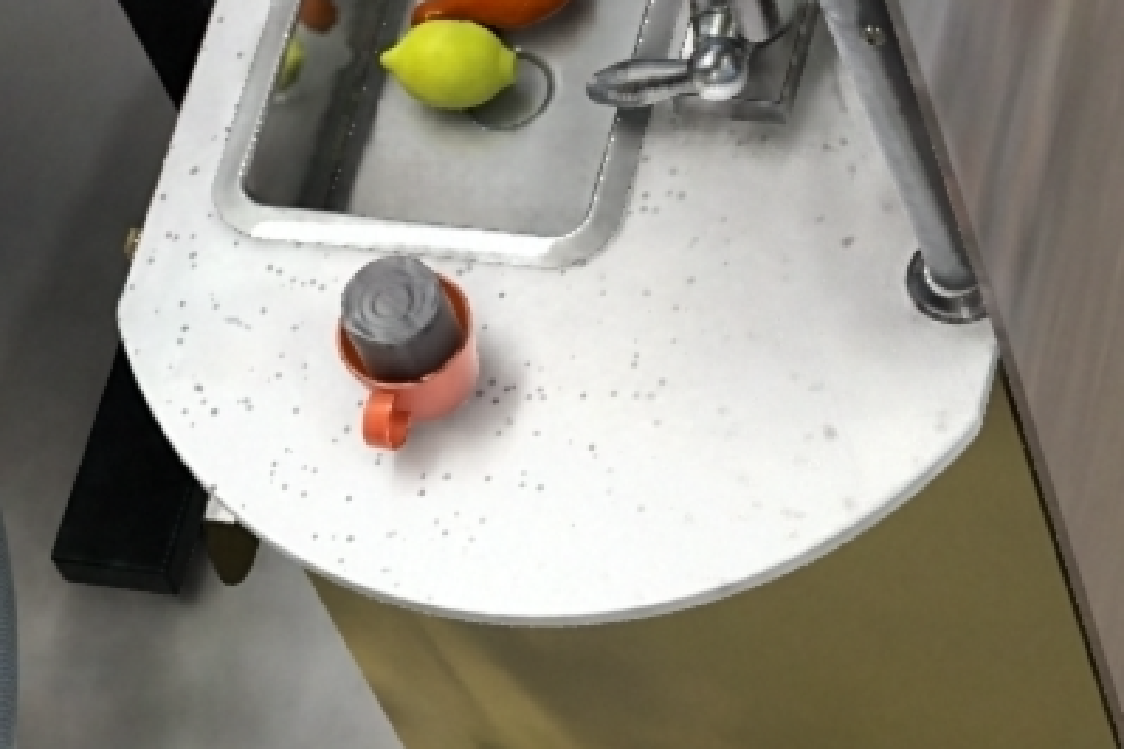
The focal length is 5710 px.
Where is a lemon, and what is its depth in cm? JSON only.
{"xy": [485, 66], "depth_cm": 253.6}
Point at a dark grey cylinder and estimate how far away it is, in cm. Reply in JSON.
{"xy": [381, 305], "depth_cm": 236.3}
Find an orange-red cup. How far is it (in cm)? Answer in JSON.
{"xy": [440, 392], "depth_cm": 238.2}
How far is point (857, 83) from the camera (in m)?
2.236
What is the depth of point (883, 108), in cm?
224.6
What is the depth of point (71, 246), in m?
3.191
